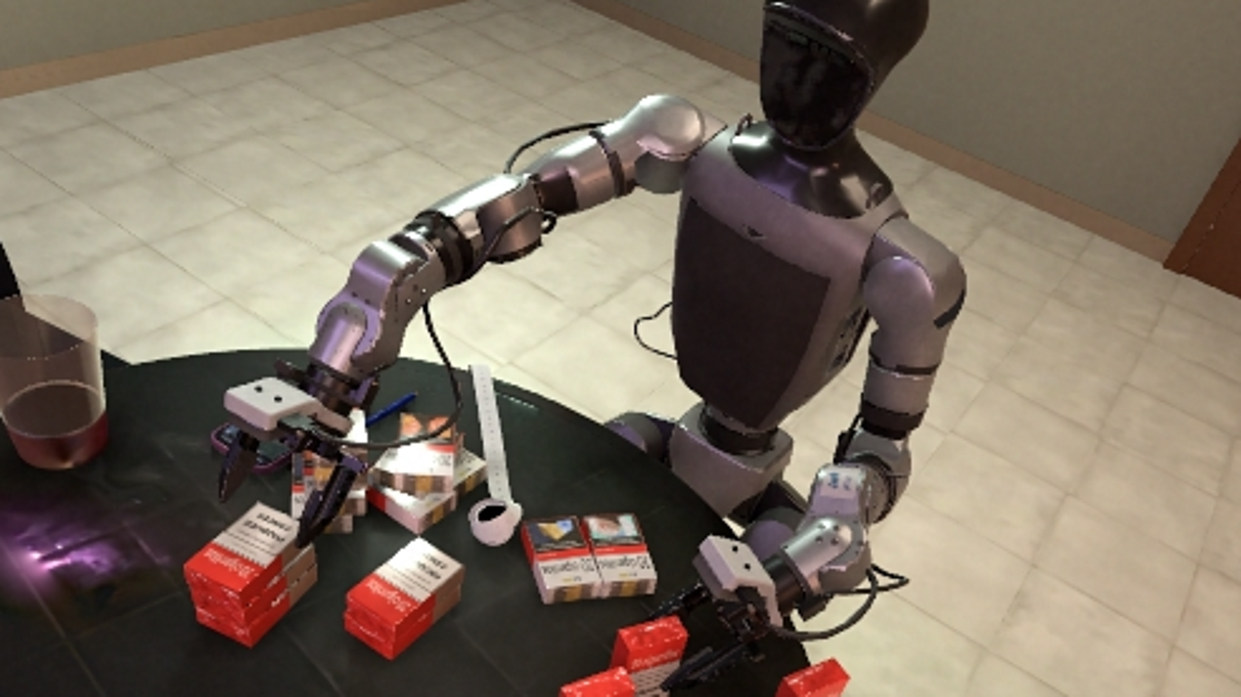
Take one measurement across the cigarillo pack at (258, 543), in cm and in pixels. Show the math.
Actual size ≈ 9.4 cm
Edges: (206, 592), (289, 516)
Size in the image = sqrt((289 - 206)^2 + (592 - 516)^2) = 113 px
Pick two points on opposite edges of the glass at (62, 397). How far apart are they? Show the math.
Actual size ≈ 16.3 cm
Edges: (14, 297), (92, 460)
Size in the image = sqrt((92 - 14)^2 + (460 - 297)^2) = 181 px
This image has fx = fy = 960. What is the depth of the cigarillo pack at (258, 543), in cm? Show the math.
Distance = focal length * actual size / size in the image = 960 * 9.4 / 113 = 79.9 cm
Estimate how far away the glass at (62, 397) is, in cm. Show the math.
Distance = focal length * actual size / size in the image = 960 * 16.3 / 181 = 86.5 cm
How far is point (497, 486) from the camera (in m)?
1.020
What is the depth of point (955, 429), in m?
2.535
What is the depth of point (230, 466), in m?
0.818
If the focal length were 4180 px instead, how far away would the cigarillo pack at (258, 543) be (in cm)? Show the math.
Distance = focal length * actual size / size in the image = 4180 * 9.4 / 113 = 347.7 cm
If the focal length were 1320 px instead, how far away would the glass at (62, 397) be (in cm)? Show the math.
Distance = focal length * actual size / size in the image = 1320 * 16.3 / 181 = 118.9 cm
